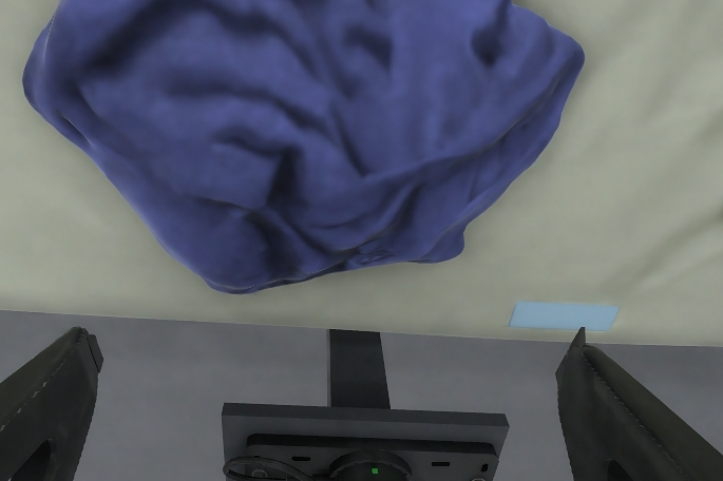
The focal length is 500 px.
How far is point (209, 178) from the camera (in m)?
0.212
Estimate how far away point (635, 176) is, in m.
0.303
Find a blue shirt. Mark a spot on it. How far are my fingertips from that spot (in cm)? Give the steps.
Where the fingertips would meet: pixel (329, 355), depth: about 10.1 cm
Blue shirt: pixel (292, 138), depth: about 20.6 cm
Forward = object depth - fingertip depth = 20.6 - 10.1 = 10.5 cm
Right of the fingertips: about -1.2 cm
Down from the fingertips: about -5.8 cm
Straight-line distance = sqrt(forward^2 + right^2 + down^2) = sqrt(10.5^2 + (-1.2)^2 + (-5.8)^2) = 12.1 cm
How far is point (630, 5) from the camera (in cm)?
25.6
